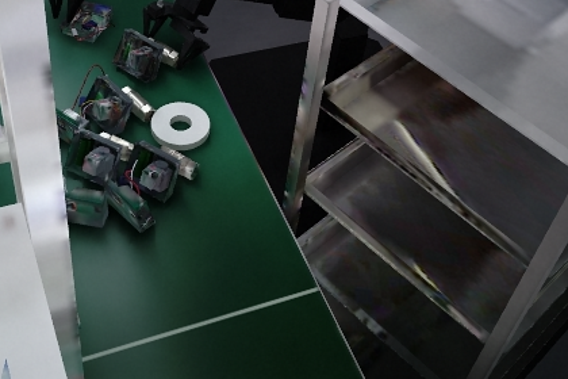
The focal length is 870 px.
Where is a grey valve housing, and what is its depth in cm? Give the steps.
Position in the image: (135, 53)
Edges: (135, 77), (154, 39)
Span in pixels = √((154 − 135)² + (77 − 39)²) = 42 px
Actual span ≈ 8.6 cm
Distance = focal length × actual span ÷ span in pixels = 870 × 8.6 ÷ 42 = 178.1 cm
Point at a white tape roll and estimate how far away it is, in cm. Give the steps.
Position in the image: (183, 141)
Edges: (151, 126), (209, 126)
Span in pixels = 209 − 151 = 58 px
Actual span ≈ 11.0 cm
Distance = focal length × actual span ÷ span in pixels = 870 × 11.0 ÷ 58 = 165.0 cm
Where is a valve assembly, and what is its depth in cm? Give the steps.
Position in the image: (146, 164)
Edges: (151, 195), (169, 149)
Span in pixels = √((169 − 151)² + (195 − 149)²) = 49 px
Actual span ≈ 9.4 cm
Distance = focal length × actual span ÷ span in pixels = 870 × 9.4 ÷ 49 = 166.9 cm
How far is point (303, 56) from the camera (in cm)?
268.3
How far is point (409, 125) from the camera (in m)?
1.440
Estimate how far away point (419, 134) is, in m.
1.428
